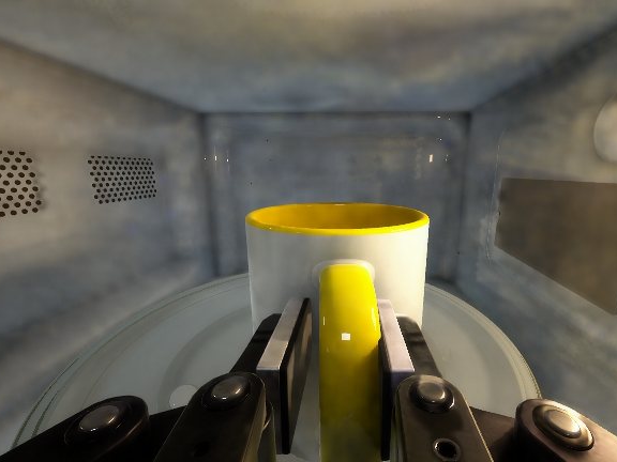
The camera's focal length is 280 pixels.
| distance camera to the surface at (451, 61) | 138 millimetres |
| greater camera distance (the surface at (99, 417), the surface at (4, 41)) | The surface at (4, 41) |
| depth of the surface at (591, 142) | 105 millimetres |
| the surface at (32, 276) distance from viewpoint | 187 millimetres |
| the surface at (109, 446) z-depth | 44 millimetres |
